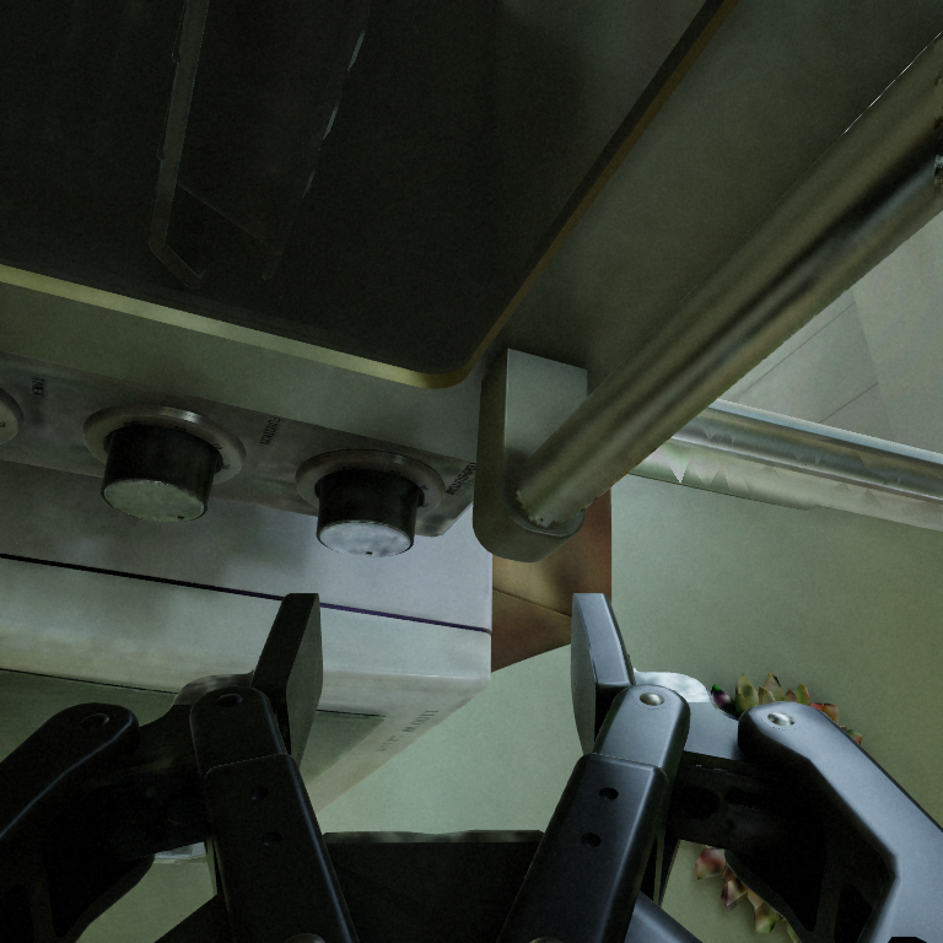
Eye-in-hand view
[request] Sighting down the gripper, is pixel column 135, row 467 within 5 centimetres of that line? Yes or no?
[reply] No
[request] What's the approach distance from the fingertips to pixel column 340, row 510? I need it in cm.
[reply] 8.5 centimetres
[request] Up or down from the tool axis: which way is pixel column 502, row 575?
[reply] Down
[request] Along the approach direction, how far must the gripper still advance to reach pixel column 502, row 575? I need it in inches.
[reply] 10.3 inches
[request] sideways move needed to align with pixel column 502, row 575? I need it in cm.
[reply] 2.0 centimetres to the right
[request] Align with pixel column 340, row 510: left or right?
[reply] Left
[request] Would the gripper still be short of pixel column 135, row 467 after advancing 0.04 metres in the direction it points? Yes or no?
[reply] Yes
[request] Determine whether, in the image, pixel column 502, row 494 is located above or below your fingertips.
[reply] Above
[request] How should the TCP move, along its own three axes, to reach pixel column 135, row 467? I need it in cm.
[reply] 8.5 centimetres to the left / 1.0 centimetres up / 7.1 centimetres forward
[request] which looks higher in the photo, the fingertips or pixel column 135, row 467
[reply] Pixel column 135, row 467
